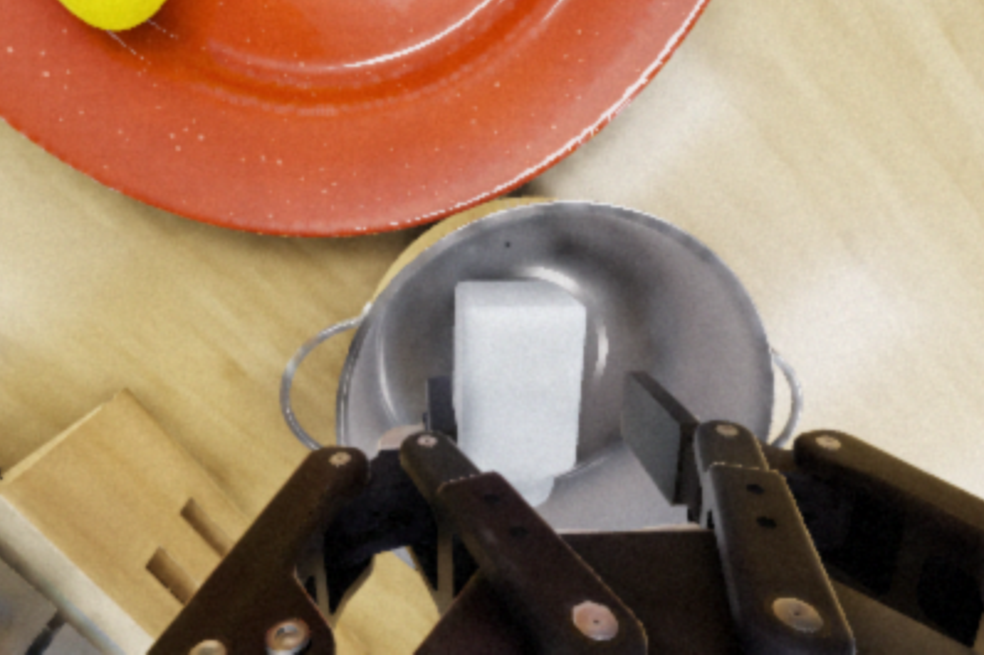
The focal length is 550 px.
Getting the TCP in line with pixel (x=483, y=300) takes 1.6 centimetres to the left and 2.9 centimetres up.
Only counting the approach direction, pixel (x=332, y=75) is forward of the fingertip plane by 3.0 centimetres.
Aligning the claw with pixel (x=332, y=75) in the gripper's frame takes 6.2 centimetres to the left and 9.7 centimetres up.
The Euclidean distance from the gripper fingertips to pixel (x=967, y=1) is 19.3 centimetres.
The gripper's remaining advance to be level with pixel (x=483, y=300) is 0.6 centimetres.
